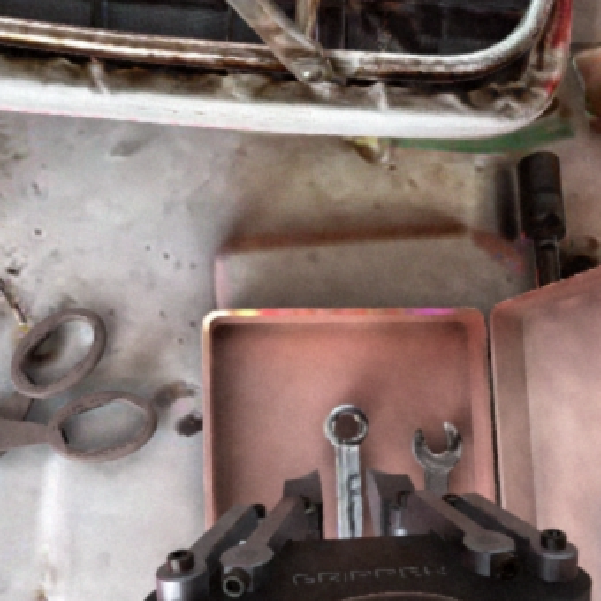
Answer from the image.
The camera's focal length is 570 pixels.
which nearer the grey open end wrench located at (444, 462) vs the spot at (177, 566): the spot at (177, 566)
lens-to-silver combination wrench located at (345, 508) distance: 221 millimetres
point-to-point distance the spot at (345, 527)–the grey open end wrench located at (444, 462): 50 millimetres
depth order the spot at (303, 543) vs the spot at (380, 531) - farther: the spot at (380, 531)
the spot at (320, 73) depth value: 191 millimetres
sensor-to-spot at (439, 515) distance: 130 millimetres
